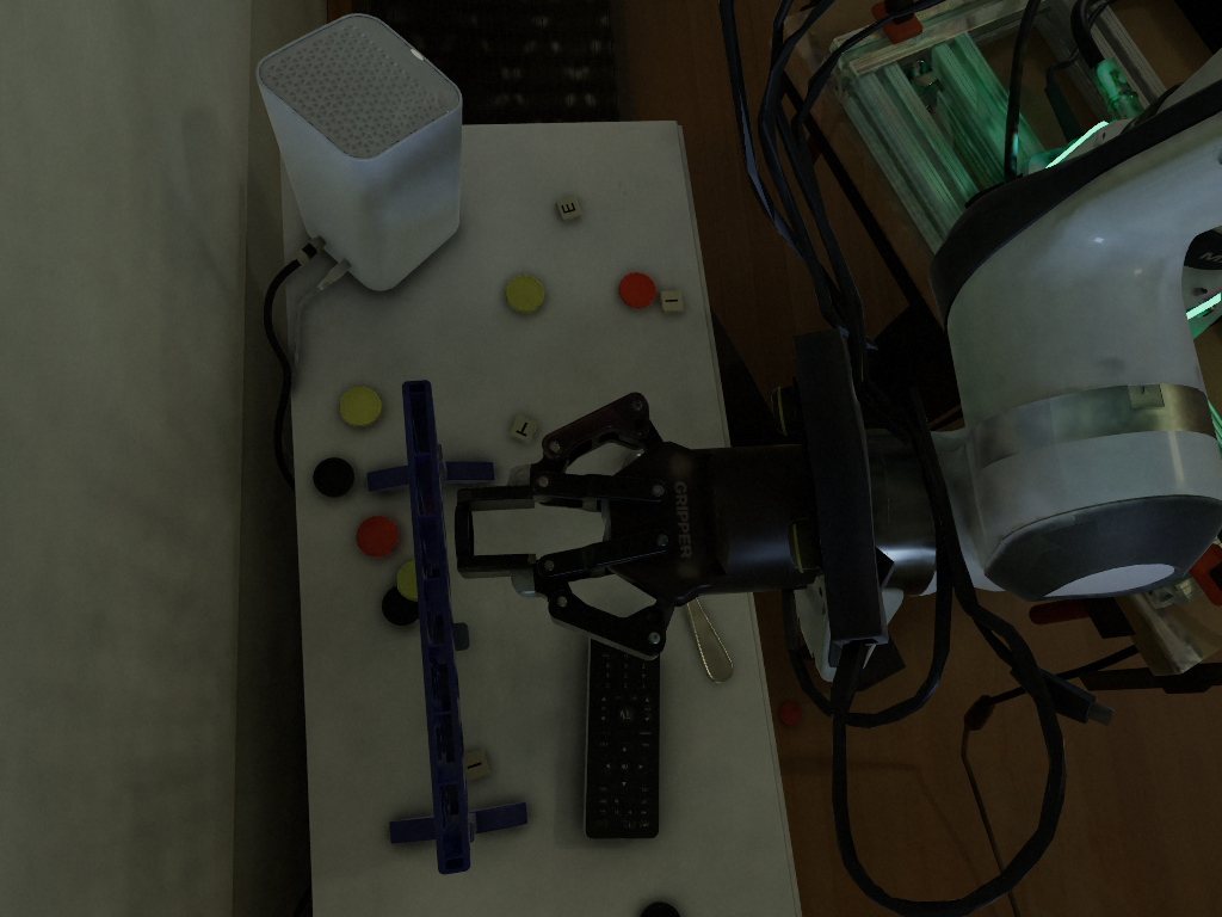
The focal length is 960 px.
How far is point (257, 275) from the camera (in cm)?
90.1
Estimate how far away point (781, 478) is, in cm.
46.0
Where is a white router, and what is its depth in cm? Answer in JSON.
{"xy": [370, 140], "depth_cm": 61.4}
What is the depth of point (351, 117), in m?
0.616
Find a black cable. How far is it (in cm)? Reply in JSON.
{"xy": [269, 307], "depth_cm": 77.4}
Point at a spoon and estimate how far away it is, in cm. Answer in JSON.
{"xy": [722, 665], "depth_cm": 76.9}
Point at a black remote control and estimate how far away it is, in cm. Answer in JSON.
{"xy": [622, 715], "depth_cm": 72.4}
